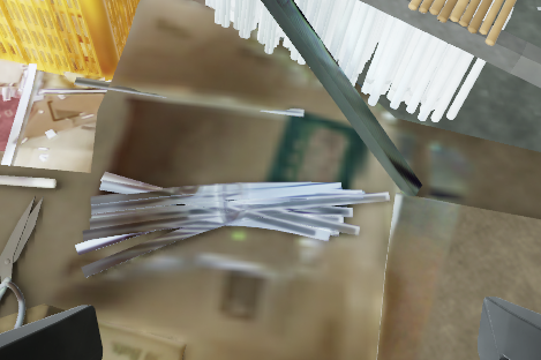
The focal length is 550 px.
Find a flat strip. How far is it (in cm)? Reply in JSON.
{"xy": [241, 186], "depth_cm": 75.5}
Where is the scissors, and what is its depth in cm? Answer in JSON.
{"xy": [19, 241], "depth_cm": 67.2}
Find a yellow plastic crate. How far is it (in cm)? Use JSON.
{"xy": [105, 40], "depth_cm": 111.2}
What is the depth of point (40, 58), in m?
1.180
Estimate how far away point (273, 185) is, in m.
0.764
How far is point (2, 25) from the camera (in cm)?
112.5
